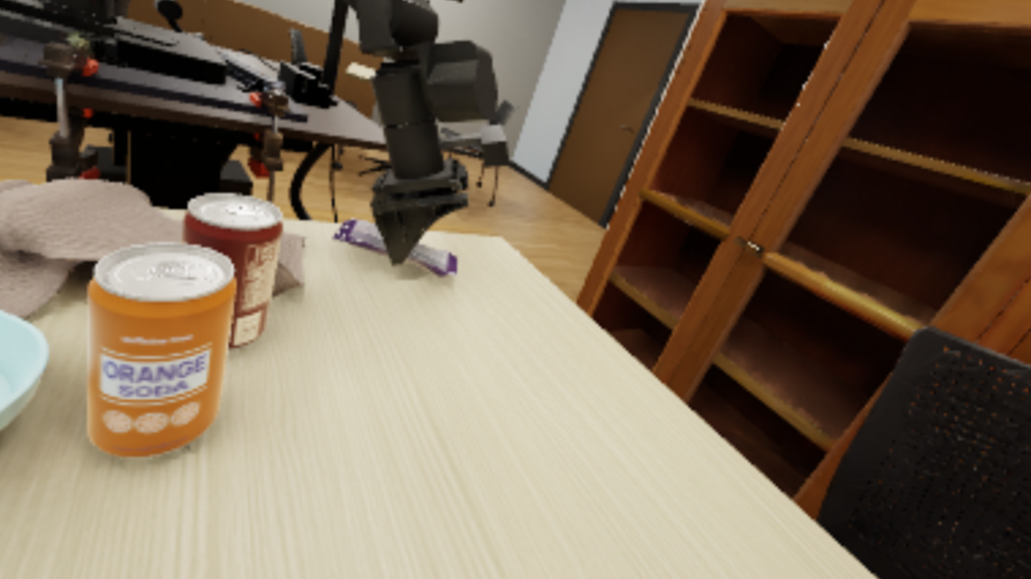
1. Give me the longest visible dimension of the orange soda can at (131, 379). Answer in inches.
The actual length of the orange soda can at (131, 379) is close to 4.4 inches.
